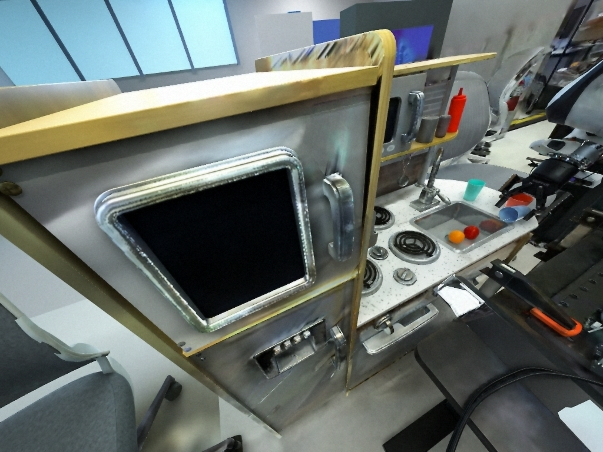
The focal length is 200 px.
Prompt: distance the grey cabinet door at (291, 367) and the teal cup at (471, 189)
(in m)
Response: 0.798 meters

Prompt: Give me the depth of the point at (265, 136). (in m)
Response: 0.154 meters

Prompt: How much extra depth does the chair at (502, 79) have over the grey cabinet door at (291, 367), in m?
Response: 1.192 meters

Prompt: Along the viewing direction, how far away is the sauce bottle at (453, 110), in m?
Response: 0.559 meters

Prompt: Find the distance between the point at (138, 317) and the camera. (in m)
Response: 0.193 meters

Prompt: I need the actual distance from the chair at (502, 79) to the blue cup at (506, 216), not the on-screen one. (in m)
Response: 1.785 meters

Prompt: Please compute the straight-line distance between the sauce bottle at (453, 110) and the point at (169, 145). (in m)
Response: 0.717 meters

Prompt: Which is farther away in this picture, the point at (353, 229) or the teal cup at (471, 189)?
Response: The teal cup at (471, 189)

